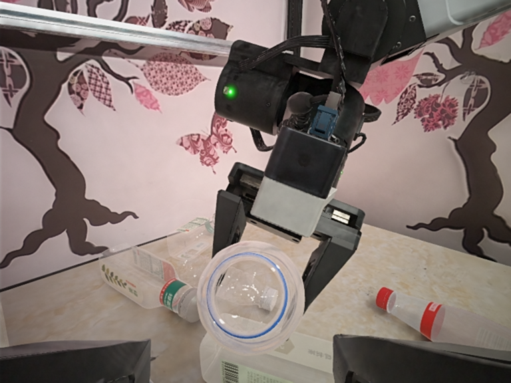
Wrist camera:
[request] What is the depth value of the clear plastic bottle at pixel x=242, y=305? In m, please.
[reply] 0.238
[request] How much is the width of the clear plastic bottle at pixel x=242, y=305? In m, please.
[reply] 0.050
